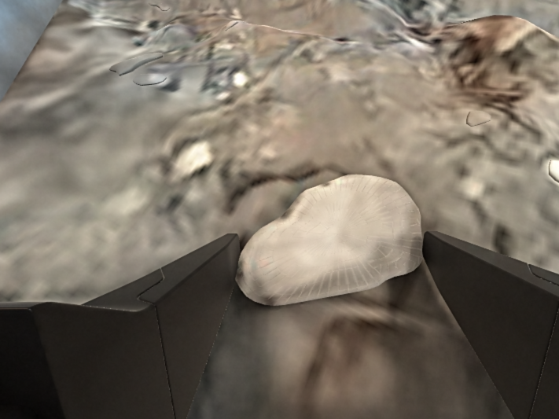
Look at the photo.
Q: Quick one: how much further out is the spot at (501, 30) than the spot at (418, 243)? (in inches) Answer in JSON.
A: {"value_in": 1.6}
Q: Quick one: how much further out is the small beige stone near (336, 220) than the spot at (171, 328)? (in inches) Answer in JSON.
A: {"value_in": 1.7}
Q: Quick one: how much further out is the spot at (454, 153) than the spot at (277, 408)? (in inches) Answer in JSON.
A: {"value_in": 1.0}
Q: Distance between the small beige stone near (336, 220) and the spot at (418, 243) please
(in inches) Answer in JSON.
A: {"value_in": 1.3}
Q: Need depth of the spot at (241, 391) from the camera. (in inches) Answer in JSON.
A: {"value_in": 4.1}
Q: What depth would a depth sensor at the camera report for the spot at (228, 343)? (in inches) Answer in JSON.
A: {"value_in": 4.5}
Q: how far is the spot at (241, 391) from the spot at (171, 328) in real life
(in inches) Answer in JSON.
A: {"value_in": 2.1}
